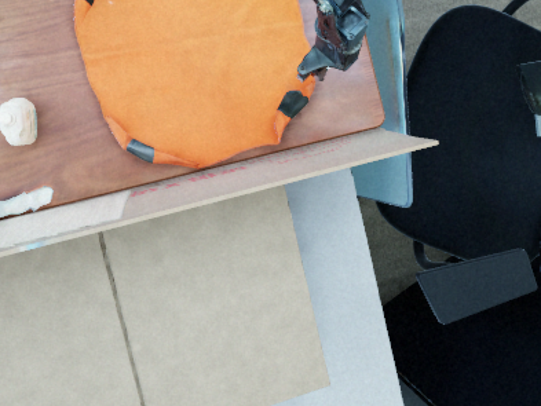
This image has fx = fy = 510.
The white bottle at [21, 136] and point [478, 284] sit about 72.9 centimeters from each other.
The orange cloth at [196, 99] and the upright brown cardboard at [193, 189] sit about 14.6 centimeters from each other.
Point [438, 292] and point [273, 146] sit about 37.7 centimeters from each other.
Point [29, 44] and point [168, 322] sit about 40.6 centimeters from each other.
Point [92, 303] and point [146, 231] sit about 11.3 centimeters from each other.
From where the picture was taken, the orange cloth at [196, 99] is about 68.3 centimeters away.
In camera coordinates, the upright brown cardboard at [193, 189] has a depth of 60.7 centimeters.
